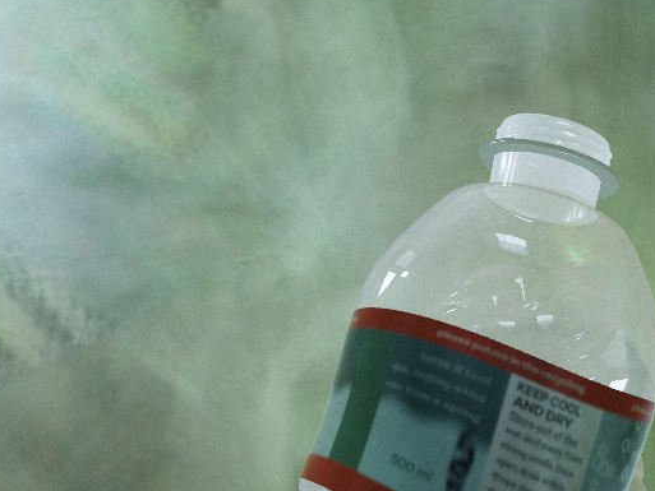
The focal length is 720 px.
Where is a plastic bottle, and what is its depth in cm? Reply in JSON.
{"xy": [462, 452], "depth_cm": 13.3}
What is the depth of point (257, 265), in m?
0.178
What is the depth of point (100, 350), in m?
0.151
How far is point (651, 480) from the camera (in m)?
0.247
